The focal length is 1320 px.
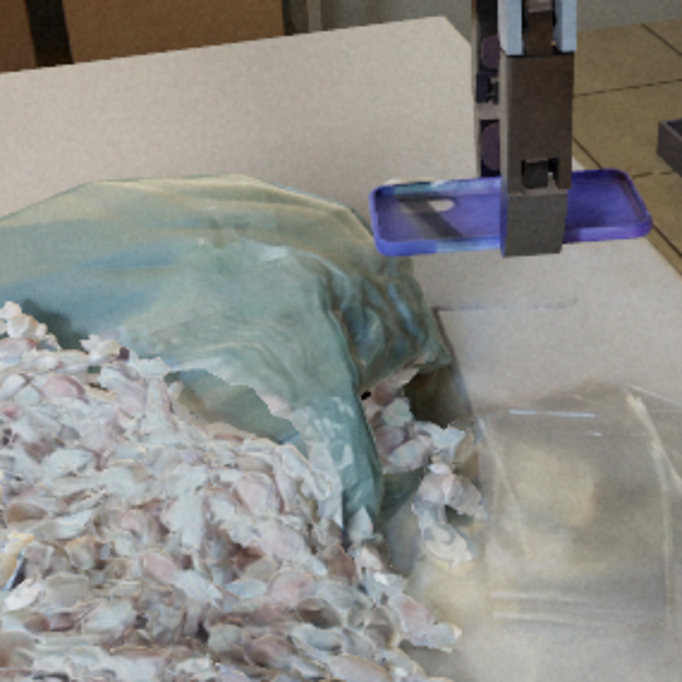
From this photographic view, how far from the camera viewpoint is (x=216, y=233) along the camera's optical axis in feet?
3.069

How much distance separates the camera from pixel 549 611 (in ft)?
2.461

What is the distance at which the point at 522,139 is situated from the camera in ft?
2.277

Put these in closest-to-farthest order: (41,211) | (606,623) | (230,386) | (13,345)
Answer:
(606,623) < (230,386) < (13,345) < (41,211)

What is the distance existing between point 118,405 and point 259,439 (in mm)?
94

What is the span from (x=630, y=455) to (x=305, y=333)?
0.231 m

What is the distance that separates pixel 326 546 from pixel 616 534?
17.6cm

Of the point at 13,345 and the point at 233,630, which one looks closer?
the point at 233,630

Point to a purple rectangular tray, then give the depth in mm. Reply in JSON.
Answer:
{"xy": [396, 216], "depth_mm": 808}

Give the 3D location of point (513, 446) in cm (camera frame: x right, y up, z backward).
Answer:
(11.5, -7.0, -87.6)

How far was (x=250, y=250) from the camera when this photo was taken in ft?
2.975

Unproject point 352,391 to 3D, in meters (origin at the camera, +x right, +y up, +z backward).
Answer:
(0.008, -0.030, -0.793)

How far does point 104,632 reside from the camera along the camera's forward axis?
0.667 meters

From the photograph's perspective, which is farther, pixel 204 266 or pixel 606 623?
pixel 204 266

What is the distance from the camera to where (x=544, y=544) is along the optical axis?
0.794m

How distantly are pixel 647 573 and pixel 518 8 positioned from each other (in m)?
0.338

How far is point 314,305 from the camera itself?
0.829m

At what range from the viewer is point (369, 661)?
2.322 ft
